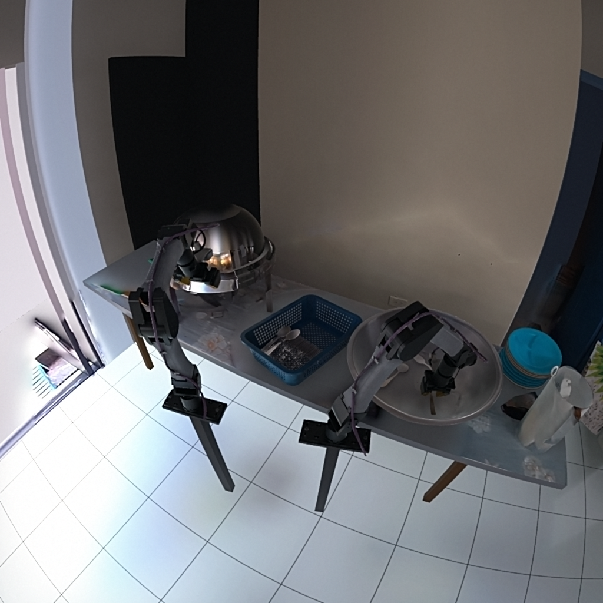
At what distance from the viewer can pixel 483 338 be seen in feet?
3.311

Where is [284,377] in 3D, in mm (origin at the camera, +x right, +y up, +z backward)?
(-56, -256, -1027)

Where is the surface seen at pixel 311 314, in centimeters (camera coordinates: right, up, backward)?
(4.4, -5.6, -133.1)

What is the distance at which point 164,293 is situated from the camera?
0.635 meters

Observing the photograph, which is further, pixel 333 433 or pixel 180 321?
pixel 180 321

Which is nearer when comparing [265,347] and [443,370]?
[443,370]

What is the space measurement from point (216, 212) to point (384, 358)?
810 mm

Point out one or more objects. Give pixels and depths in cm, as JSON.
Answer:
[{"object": "plastic pitcher", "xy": [562, 388], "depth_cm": 76.0}, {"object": "blue plate", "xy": [529, 355], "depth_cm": 99.0}]

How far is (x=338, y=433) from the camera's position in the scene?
781 mm

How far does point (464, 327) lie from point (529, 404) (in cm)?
39.8

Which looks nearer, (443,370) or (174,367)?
(174,367)

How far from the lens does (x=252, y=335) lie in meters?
1.135

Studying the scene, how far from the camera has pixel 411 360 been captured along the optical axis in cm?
113.6

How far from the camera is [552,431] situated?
679mm

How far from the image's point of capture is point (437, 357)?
113.7cm

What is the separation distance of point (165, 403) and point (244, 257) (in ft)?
1.933

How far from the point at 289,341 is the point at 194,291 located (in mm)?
404

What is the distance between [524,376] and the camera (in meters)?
0.947
